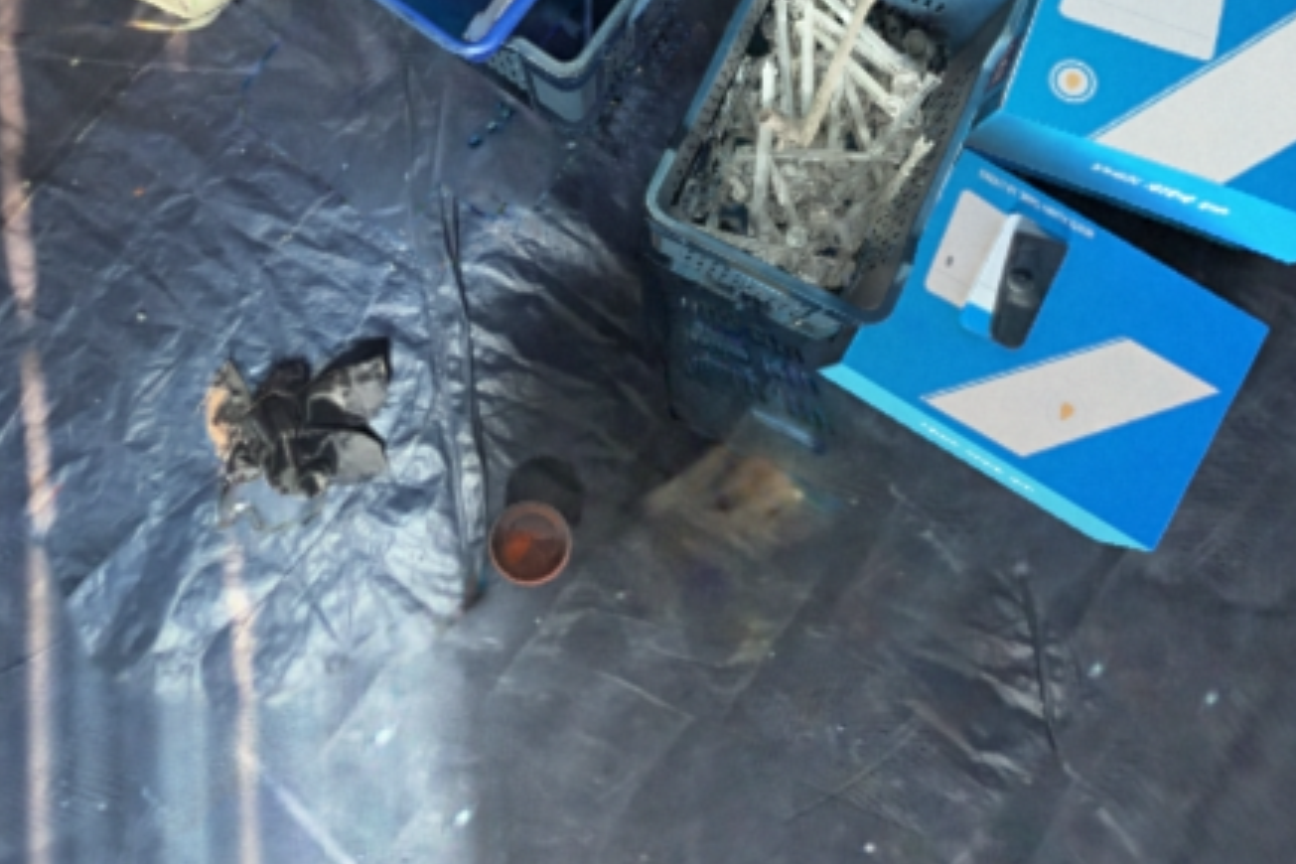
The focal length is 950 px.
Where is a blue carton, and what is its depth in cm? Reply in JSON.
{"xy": [1151, 409], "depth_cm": 127.0}
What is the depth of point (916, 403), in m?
1.26
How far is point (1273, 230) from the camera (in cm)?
122.5
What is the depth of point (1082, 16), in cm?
118.7
